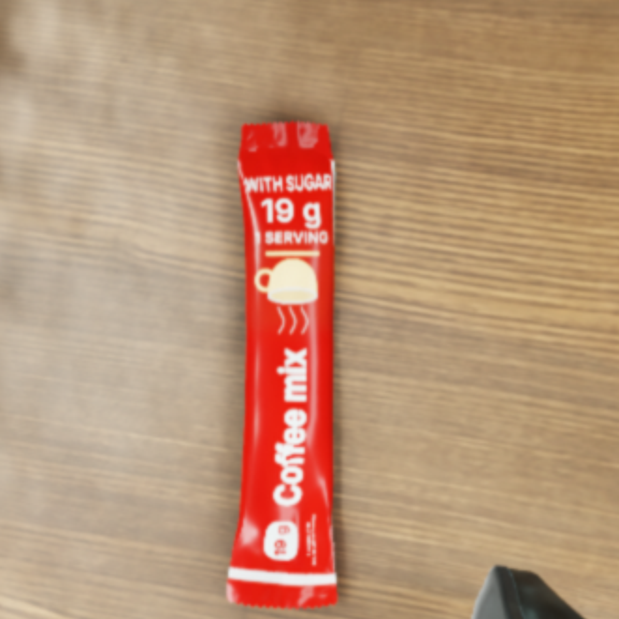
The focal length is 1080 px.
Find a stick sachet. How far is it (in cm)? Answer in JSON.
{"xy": [298, 399], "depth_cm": 34.7}
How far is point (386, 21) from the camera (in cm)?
35.7
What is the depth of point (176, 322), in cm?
36.7
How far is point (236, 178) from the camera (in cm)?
36.5
